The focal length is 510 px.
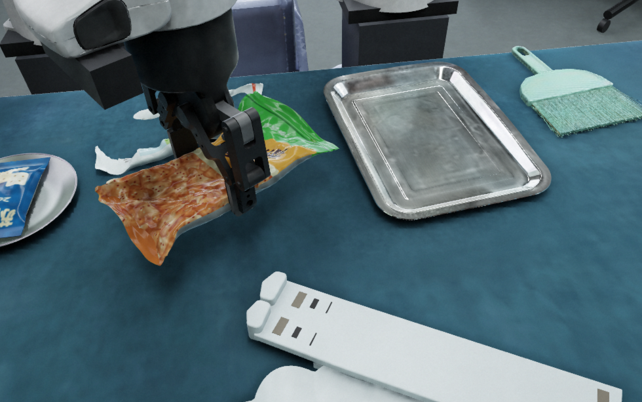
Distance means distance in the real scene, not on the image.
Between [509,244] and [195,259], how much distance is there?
0.926 ft

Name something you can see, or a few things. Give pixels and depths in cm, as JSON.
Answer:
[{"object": "silver metal tray", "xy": [454, 128], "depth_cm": 58.1}, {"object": "long white slab", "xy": [457, 361], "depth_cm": 36.8}, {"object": "snack bag", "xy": [155, 220], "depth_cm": 41.4}, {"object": "blue cookie packet", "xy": [16, 195], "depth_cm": 49.2}, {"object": "light green hand brush", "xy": [556, 89], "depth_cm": 62.2}]

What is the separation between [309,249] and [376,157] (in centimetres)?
14.2

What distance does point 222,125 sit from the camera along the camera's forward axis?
0.345 meters

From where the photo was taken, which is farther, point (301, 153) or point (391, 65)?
point (391, 65)

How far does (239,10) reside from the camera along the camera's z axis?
2.617 feet

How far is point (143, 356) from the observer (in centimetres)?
39.3

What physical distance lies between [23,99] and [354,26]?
1.588 ft

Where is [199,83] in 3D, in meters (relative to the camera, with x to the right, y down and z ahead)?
(-0.081, -0.078, 0.341)

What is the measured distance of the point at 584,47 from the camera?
0.709 metres

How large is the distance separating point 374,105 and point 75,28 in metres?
0.397

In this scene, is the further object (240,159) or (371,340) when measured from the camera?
(371,340)

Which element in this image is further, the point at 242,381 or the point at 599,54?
the point at 599,54

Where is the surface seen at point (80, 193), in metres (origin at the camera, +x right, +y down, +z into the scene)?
(-0.246, -0.007, 0.523)

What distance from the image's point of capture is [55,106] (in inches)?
25.06

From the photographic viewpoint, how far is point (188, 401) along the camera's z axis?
36.8cm

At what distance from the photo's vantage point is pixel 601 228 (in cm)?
47.5

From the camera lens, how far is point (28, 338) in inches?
16.00
